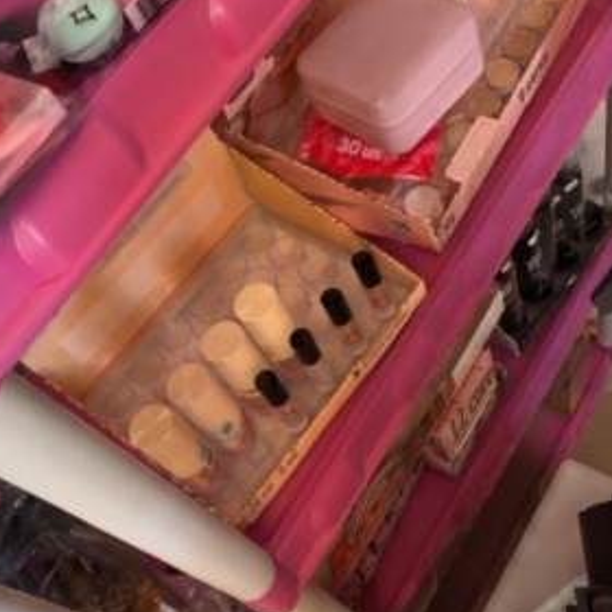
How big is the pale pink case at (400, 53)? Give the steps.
Real size ≈ 11.5 cm
Edge pixels: (335, 124), (450, 0)
Size in the image = √((450 - 335)² + (124 - 0)²) = 169 px
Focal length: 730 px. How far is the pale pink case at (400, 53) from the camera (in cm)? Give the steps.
Depth = focal length × real size / size in the image = 730 × 11.5 / 169 = 49.7 cm
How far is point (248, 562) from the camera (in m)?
0.399
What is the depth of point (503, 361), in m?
0.787
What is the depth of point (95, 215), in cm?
23.1
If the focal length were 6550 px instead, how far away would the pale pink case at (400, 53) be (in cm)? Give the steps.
Depth = focal length × real size / size in the image = 6550 × 11.5 / 169 = 445.7 cm
